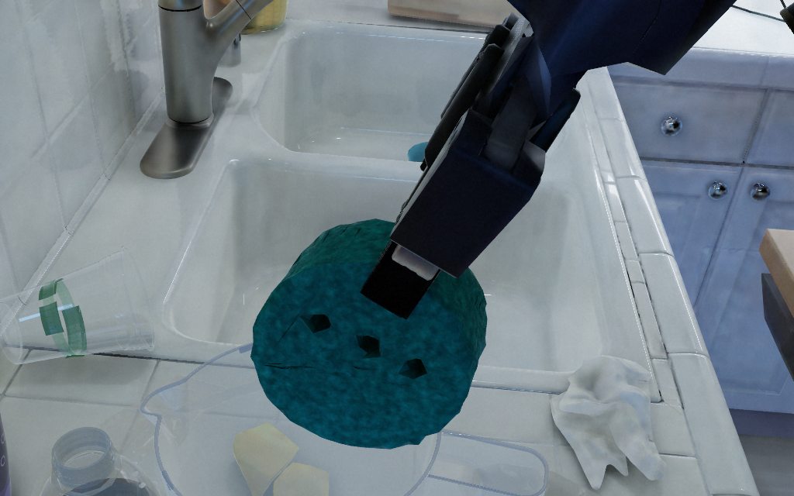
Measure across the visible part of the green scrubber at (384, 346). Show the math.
True size ≈ 8.7 cm
Edges: (279, 283), (466, 396)
Size in the image = √((466 − 279)² + (396 − 283)²) = 218 px
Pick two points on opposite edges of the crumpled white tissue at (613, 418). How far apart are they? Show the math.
True size ≈ 7.4 cm
Edges: (559, 428), (650, 413)
Size in the image = √((650 − 559)² + (428 − 413)²) = 92 px
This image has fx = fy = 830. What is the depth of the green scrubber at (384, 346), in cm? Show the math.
Depth = focal length × true size ÷ size in the image = 830 × 8.7 ÷ 218 = 33.1 cm
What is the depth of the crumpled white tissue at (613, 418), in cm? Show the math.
Depth = focal length × true size ÷ size in the image = 830 × 7.4 ÷ 92 = 66.8 cm
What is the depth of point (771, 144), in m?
1.451
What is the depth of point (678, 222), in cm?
156.0
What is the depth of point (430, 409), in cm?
33.9
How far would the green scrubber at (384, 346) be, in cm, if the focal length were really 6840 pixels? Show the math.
Depth = focal length × true size ÷ size in the image = 6840 × 8.7 ÷ 218 = 273.0 cm
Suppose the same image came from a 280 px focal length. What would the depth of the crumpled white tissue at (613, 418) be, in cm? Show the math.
Depth = focal length × true size ÷ size in the image = 280 × 7.4 ÷ 92 = 22.5 cm
